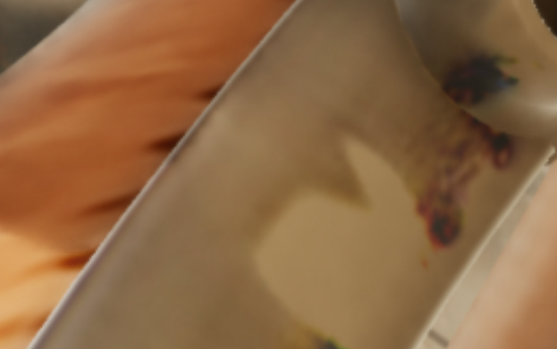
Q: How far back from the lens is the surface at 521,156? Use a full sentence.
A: The z-distance from the camera to the surface at 521,156 is 22.2 centimetres.
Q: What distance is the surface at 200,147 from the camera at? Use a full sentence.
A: From where the picture was taken, the surface at 200,147 is about 19.8 centimetres away.
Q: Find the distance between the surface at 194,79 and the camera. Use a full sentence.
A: The camera sees the surface at 194,79 at a depth of 22.1 centimetres.
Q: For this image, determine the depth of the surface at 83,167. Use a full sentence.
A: The surface at 83,167 is at a depth of 21.7 centimetres.
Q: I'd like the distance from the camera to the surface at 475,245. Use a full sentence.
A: From the lens, the surface at 475,245 is about 21.8 centimetres away.
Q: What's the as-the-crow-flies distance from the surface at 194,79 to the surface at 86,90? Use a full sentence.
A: The segment joining the surface at 194,79 and the surface at 86,90 has a length of 2.2 centimetres.
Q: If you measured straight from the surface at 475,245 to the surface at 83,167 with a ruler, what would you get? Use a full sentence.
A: In the real scene, the surface at 475,245 and the surface at 83,167 are separated by 6.1 centimetres, point to point.
